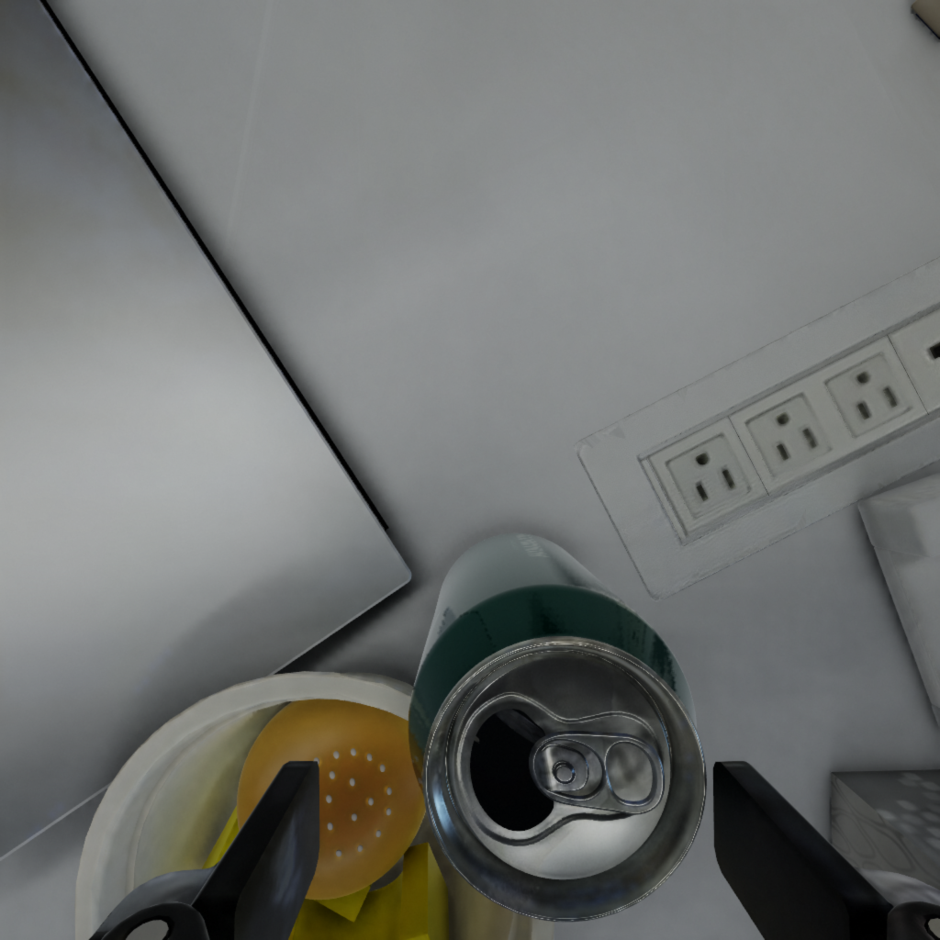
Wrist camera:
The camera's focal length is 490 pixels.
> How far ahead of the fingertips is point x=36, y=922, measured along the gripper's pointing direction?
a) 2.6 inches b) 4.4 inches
b
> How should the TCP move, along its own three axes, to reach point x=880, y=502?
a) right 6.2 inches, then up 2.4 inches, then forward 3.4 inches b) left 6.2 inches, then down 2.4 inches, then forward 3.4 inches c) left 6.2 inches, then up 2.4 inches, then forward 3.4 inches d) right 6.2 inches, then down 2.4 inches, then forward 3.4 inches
a
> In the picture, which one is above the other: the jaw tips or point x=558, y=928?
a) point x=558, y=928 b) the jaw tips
b
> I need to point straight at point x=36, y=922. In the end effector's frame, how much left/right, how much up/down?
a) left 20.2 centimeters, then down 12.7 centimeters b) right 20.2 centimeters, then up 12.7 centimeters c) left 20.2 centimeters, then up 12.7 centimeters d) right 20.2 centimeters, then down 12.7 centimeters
a
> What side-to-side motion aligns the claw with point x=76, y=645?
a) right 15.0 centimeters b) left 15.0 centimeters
b
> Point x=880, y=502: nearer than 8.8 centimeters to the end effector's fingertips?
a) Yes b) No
b
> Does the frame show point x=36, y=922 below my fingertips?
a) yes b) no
a
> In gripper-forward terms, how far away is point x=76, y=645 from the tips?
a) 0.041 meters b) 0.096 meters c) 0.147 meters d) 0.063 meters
d
